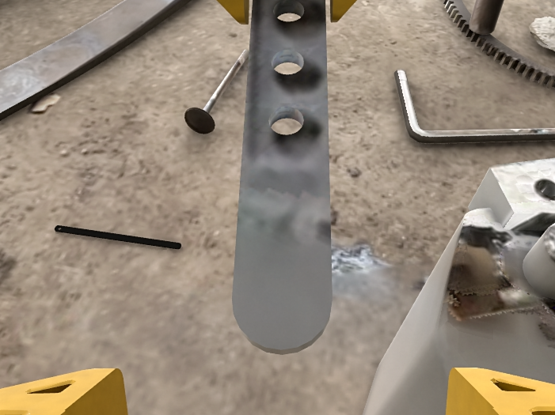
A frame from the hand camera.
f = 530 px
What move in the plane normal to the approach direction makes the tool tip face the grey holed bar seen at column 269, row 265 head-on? Translate 0.6 cm to the left and 0.1 cm up.
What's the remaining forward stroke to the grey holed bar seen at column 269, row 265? About 4.4 cm, forward only.
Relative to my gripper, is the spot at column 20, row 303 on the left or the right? Left!
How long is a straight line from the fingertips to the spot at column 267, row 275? Estimated at 4.2 cm.
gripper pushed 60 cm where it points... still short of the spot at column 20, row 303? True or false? false
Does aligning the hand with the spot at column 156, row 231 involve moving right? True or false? false
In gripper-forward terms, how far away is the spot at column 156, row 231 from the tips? 39.9 cm more.
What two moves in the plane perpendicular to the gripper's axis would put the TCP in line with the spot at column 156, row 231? In the gripper's frame, pointing the fingers straight at the spot at column 156, row 231 calls for a shift of 14.0 cm to the left and 14.3 cm down.
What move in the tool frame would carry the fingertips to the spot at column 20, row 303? In the end effector's own frame, reaching the spot at column 20, row 303 takes a move of 24.4 cm to the left, 18.2 cm down and 33.0 cm forward.
